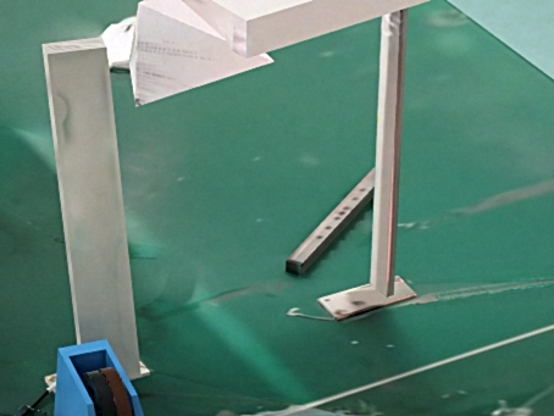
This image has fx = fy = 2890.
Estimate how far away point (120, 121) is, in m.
3.310
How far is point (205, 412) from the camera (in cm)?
285.0
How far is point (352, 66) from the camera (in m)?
3.449
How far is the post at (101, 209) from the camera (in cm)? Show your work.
True size ~ 5.9 cm
Opposite edges: (62, 215), (123, 207)
Size in the image = sqrt((123 - 62)**2 + (215 - 207)**2) = 62 px
Distance = focal length * true size / size in the image = 2890 * 5.9 / 62 = 275.0 cm
